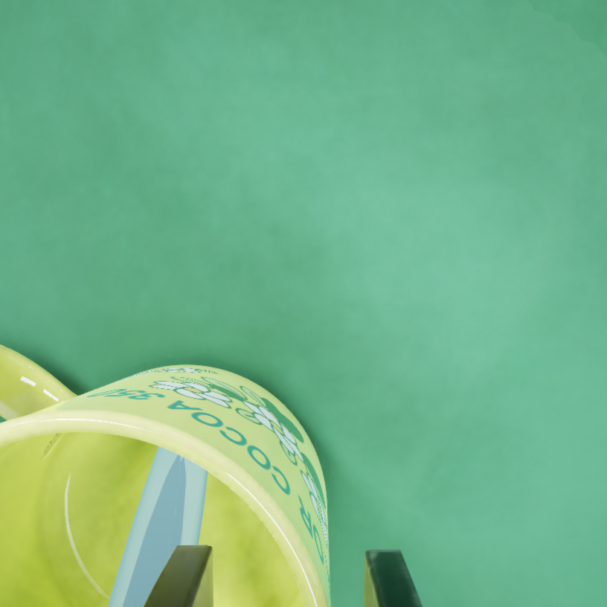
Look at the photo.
For alignment with the surface at (157, 214), the direction of travel is left.
To center the surface at (20, 359) on the tool axis, the gripper moves 7.4 cm left and 3.9 cm up.
In my own camera frame, to point at the surface at (157, 214) I have to go up.
Judging by eye, the surface at (157, 214) is 21.7 cm from the camera.
